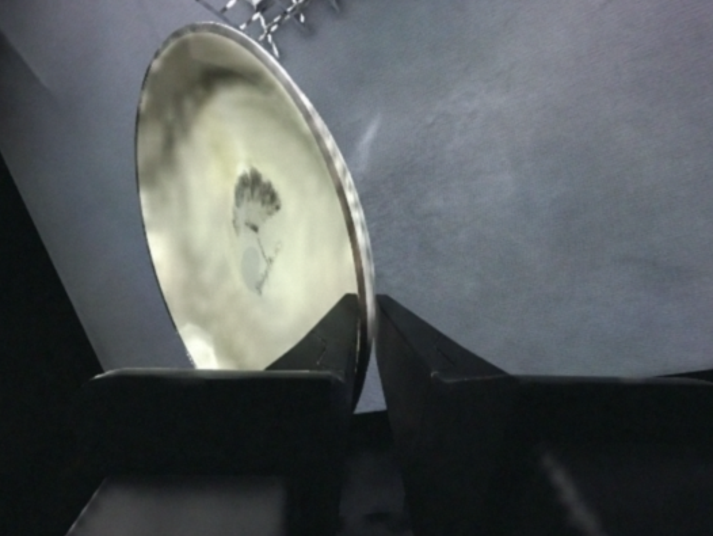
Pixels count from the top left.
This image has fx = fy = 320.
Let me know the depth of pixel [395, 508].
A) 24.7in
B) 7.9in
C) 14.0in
C)
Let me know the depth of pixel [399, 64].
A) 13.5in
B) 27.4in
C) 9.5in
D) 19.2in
C)
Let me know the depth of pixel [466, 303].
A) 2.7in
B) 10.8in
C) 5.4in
B)
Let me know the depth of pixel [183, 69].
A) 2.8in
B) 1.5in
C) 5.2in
C)
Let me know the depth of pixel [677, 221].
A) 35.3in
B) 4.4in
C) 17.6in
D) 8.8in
D)
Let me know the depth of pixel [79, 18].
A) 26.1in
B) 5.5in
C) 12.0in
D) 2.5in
C)
